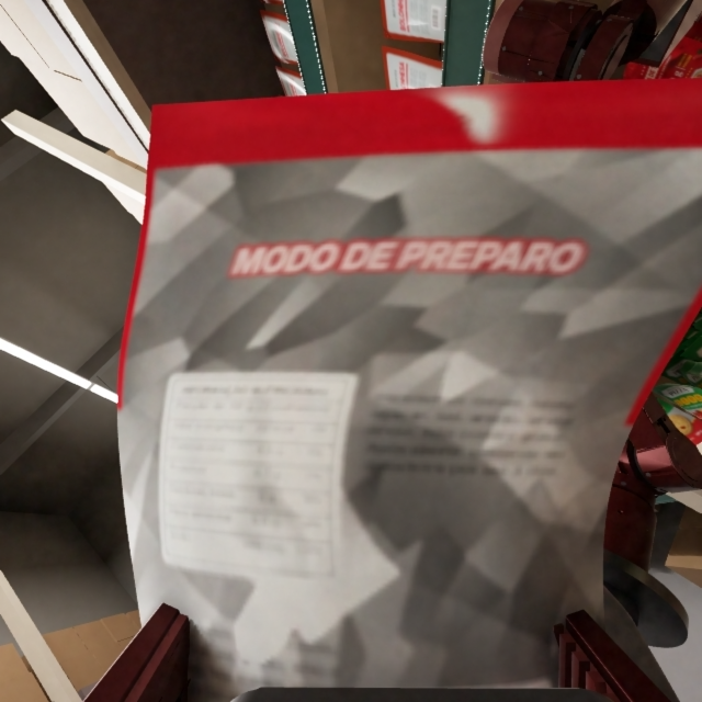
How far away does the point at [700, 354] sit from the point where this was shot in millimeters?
836
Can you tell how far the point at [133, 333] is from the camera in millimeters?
83
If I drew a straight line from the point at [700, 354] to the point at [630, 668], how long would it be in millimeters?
1079
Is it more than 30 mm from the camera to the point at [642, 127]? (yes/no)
yes
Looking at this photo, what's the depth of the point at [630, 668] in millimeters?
62
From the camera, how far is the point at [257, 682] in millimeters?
70
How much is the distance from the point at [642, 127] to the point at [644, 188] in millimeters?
12
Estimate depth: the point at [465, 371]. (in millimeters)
74
